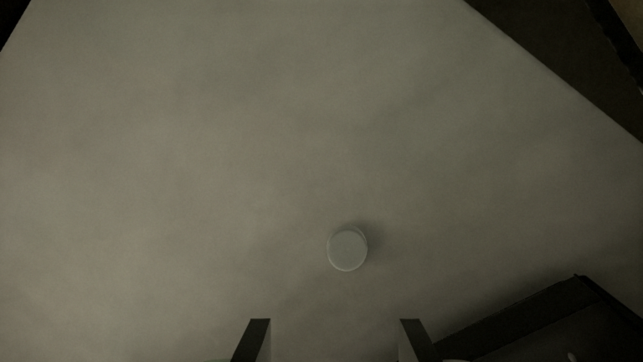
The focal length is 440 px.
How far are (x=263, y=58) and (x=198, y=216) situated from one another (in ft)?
0.36

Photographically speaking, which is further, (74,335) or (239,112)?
(74,335)

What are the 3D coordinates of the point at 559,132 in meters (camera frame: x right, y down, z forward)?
(0.147, -0.030, 0.272)

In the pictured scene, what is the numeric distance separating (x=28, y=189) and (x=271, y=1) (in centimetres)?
20.0

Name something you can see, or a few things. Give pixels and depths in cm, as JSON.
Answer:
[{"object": "white bottle lid", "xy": [341, 252], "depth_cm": 27.9}]

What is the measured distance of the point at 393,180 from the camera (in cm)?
28.0

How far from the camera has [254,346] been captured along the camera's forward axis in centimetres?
13.1

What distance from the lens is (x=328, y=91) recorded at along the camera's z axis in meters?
0.27

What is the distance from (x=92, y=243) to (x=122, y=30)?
139mm

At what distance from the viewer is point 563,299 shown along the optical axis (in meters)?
0.25

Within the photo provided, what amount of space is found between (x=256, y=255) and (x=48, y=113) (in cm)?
16.0

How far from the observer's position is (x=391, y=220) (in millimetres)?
284

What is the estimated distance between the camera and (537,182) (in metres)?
0.28

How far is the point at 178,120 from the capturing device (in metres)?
0.28

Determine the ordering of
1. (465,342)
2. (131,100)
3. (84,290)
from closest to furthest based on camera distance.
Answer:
1. (465,342)
2. (131,100)
3. (84,290)

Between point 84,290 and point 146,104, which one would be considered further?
point 84,290

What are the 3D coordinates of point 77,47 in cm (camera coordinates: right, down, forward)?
(-15.2, -8.3, 27.4)

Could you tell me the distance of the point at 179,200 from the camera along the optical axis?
287 millimetres
